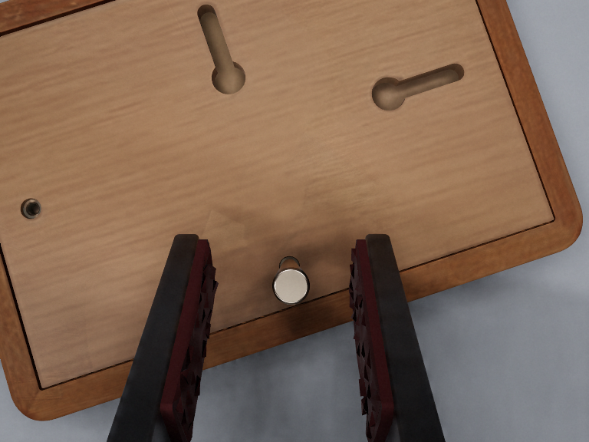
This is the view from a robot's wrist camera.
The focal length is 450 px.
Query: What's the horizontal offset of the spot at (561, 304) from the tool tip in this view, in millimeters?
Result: 92 mm right
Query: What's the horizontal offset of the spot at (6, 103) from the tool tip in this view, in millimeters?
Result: 82 mm left
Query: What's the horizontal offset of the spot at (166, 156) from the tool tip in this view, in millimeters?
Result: 35 mm left
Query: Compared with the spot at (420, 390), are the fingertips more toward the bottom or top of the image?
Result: Top
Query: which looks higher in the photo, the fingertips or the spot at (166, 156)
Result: The spot at (166, 156)
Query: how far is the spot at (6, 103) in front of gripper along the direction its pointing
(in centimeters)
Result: About 4.9 cm
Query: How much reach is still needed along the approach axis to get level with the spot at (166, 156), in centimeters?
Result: About 3.8 cm
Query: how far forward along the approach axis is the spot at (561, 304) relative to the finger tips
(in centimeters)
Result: About 2.1 cm
